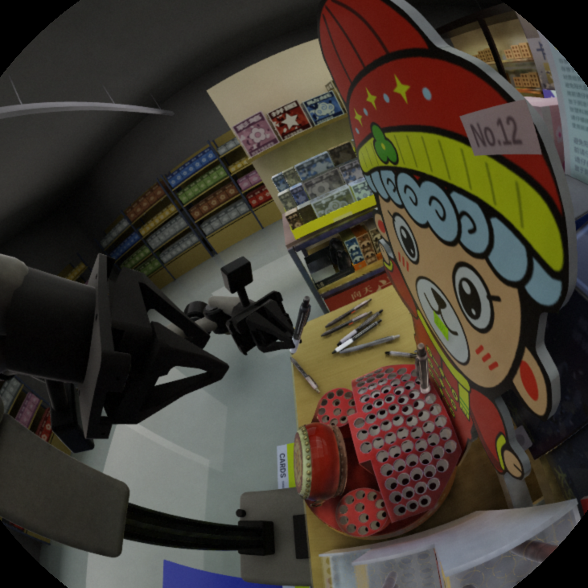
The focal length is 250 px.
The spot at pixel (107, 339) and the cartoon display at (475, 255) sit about 0.153 m from each other.
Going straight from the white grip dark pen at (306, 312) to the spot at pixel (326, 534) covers 0.380 m.
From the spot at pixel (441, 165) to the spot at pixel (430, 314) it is 0.133 m.
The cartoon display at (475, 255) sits 0.083 m from the camera.
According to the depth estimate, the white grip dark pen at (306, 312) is 0.266 m from the camera.
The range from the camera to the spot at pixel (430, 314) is 0.179 m.
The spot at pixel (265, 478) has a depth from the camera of 1.087 m.
